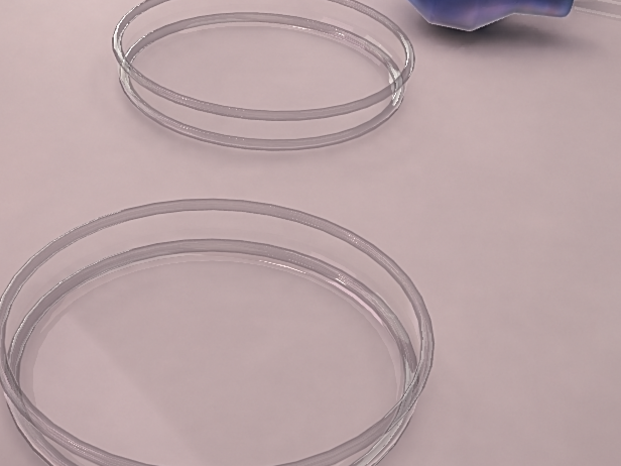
Question: What's the camera-distance offset of pixel x=83, y=112 beyond the petri dish at pixel x=218, y=417 in millimeters?
Answer: 95 millimetres.

Question: What's the camera-distance offset of pixel x=500, y=57 beyond pixel x=615, y=254 in millimeters?
Answer: 86 millimetres.

Question: What's the camera-distance offset of pixel x=111, y=60 beyond pixel x=512, y=199 in millimeters?
Answer: 47 millimetres.

Question: What distance is pixel x=565, y=196 from the camera at in millimeters?
Answer: 312 millimetres.

